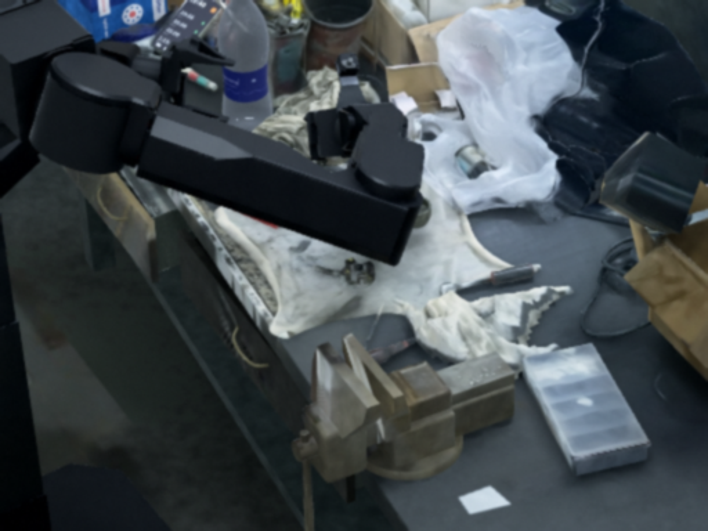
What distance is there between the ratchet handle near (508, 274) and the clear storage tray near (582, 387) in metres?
0.28
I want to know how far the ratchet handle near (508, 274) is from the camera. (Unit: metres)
3.40
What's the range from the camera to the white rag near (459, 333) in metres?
3.29
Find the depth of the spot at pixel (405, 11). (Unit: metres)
3.74
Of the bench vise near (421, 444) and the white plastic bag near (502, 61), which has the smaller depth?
bench vise
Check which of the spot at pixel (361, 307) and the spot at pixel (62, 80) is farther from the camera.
spot at pixel (361, 307)
